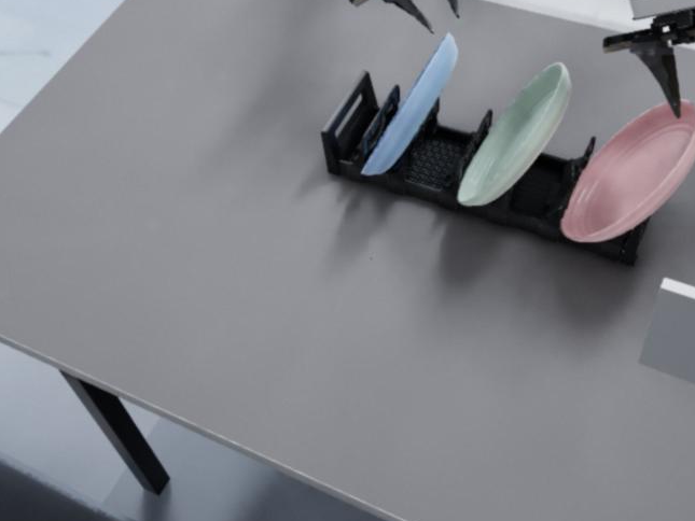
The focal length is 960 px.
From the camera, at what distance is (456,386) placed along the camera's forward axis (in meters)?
1.041

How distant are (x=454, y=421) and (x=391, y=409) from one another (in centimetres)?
6.8

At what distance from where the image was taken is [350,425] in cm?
102.8

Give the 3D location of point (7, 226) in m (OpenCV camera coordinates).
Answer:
(-0.445, -0.044, 1.252)

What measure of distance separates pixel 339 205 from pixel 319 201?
2.7 centimetres

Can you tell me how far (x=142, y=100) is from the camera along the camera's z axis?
1363 millimetres

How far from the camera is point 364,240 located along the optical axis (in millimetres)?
1172

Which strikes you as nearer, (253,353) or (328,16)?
(253,353)

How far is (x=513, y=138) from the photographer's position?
118.8cm

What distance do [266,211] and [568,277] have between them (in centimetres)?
38.2

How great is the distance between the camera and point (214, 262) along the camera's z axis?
117.8cm

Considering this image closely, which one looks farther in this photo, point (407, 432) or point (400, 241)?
point (400, 241)

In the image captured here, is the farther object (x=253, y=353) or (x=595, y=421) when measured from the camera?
(x=253, y=353)

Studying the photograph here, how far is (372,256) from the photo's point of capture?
45.51 inches

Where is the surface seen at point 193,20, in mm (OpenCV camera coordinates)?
(-235, -366, 1454)

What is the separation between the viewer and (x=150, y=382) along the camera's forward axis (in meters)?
1.088

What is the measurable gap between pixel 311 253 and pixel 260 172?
15.5 cm
